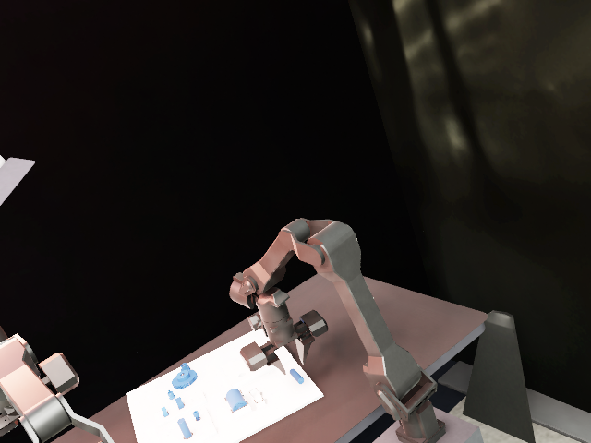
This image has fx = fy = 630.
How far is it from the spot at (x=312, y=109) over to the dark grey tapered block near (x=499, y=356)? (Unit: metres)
Roughly 1.07 m
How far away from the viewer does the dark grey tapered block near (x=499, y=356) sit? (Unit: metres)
Roughly 2.19 m
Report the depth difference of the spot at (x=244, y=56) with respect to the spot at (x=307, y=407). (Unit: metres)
Roughly 0.75 m
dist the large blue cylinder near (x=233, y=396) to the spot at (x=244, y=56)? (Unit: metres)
Roughly 1.14 m
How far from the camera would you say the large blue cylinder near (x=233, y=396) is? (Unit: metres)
Roughly 1.34 m
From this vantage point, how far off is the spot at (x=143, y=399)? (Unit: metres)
Roughly 1.51 m
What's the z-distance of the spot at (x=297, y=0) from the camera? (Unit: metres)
Roughly 2.14 m
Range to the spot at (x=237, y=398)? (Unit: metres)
Roughly 1.33 m
